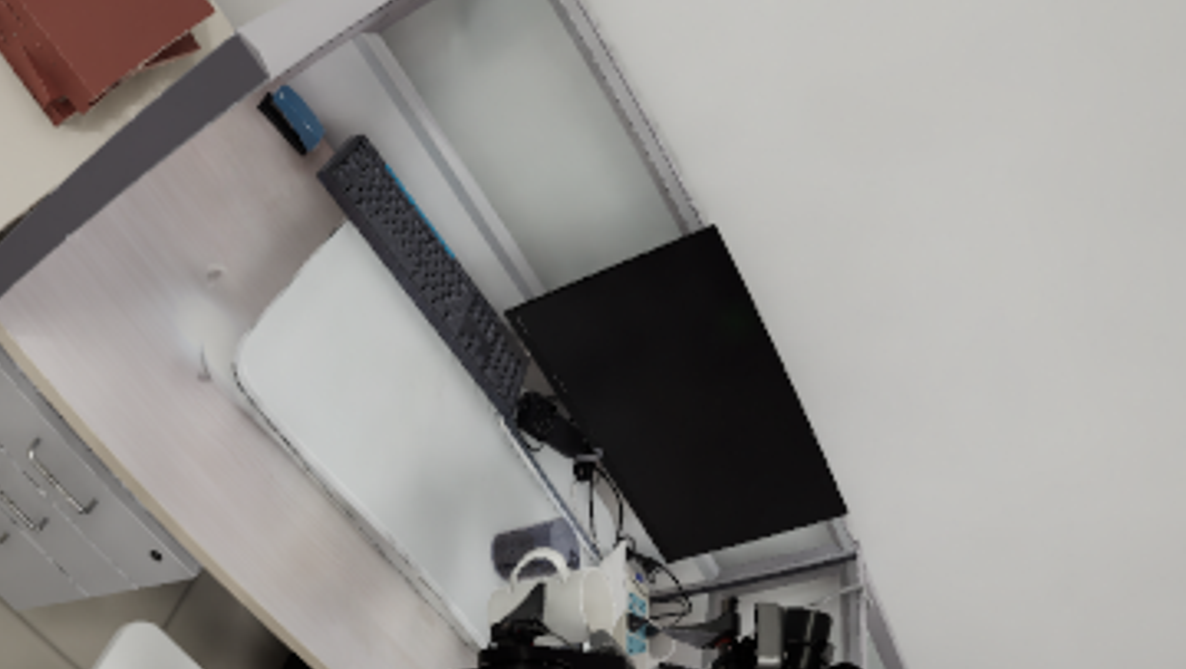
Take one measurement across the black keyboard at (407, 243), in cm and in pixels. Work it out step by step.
Physical size ≈ 44.9 cm
Edges: (336, 149), (520, 394)
Size in pixels = √((520 − 336)² + (394 − 149)²) = 306 px
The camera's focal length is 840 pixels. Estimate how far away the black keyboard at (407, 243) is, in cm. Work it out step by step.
Distance = focal length × physical size / size in pixels = 840 × 44.9 / 306 = 123.3 cm
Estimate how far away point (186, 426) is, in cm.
84.1
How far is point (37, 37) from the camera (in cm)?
72.4
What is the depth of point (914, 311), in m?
1.148
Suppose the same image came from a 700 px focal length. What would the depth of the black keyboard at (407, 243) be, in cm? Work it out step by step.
Distance = focal length × physical size / size in pixels = 700 × 44.9 / 306 = 102.7 cm
